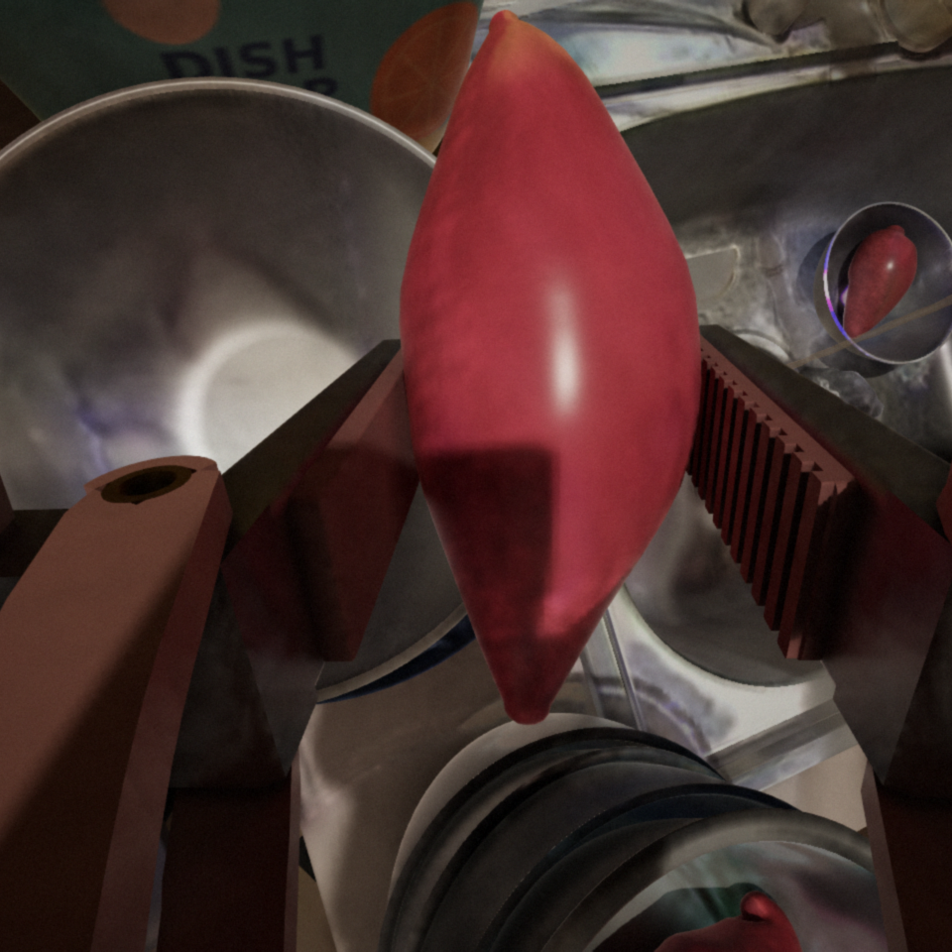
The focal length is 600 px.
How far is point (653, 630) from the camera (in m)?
0.302
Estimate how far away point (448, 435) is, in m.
0.076
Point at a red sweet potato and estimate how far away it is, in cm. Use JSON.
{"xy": [887, 270], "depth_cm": 48.2}
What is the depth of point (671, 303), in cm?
7.5
